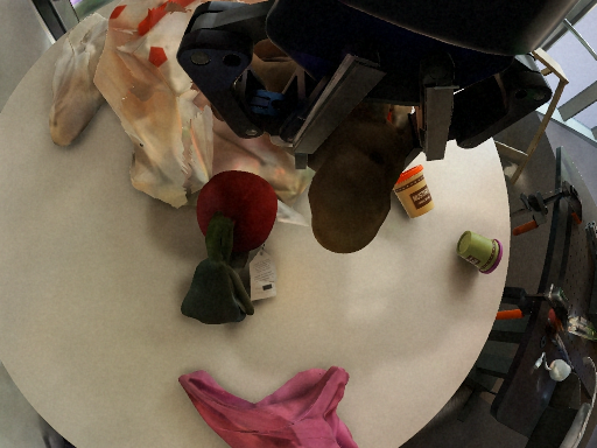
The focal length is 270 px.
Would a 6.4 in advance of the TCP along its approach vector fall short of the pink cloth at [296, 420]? No
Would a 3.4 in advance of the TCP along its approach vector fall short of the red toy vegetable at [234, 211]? No
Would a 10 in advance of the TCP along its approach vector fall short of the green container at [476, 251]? No
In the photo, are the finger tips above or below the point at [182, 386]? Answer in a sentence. The finger tips appear above the point at [182, 386] in the photo.
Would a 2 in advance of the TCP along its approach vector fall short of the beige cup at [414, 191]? Yes
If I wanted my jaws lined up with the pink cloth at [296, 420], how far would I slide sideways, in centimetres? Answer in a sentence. The left/right gap between the gripper fingers and the pink cloth at [296, 420] measures 3 cm to the left.
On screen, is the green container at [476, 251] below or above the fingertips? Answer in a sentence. In the photo, the green container at [476, 251] is below the fingertips.
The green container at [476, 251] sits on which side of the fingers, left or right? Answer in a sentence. With the gripper as reference, the green container at [476, 251] sits to the right.
